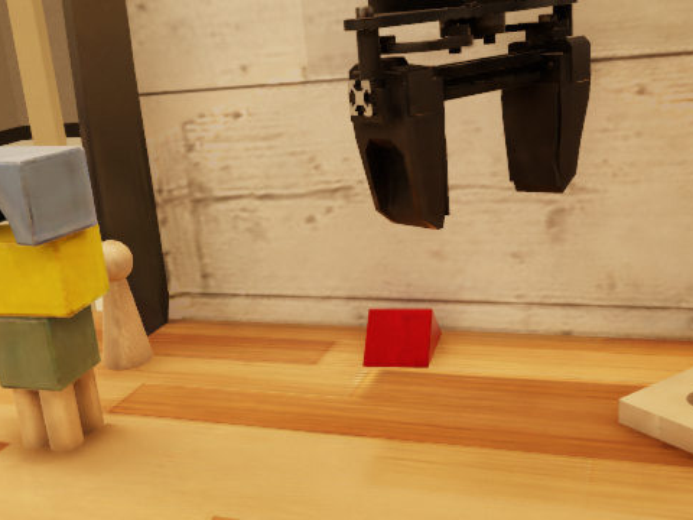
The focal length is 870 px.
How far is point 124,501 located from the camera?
29.4cm

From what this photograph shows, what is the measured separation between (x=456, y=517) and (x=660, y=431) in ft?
0.269

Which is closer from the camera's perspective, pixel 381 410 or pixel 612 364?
pixel 381 410

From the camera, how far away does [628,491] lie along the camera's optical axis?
27.4 centimetres

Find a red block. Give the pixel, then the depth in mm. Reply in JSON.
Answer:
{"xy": [410, 330], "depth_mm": 388}

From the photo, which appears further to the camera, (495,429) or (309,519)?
(495,429)

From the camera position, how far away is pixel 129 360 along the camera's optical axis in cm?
40.6

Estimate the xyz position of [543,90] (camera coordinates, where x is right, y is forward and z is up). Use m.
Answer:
(0.067, 0.299, 0.058)

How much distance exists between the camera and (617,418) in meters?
0.320

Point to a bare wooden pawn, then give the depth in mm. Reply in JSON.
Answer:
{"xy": [127, 332], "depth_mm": 405}

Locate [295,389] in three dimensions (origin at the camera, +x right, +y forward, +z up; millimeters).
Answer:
(-22, 369, -55)

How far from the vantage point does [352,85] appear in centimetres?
25.7

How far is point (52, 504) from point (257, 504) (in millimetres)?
73

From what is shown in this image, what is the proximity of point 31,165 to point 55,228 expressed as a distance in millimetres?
24

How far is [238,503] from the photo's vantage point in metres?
0.287

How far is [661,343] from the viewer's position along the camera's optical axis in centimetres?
38.1

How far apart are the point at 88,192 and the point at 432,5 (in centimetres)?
13.6

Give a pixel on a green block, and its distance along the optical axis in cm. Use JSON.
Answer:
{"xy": [19, 364], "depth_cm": 32.0}

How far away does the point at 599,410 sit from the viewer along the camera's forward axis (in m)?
0.327

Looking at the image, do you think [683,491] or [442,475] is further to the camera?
[442,475]
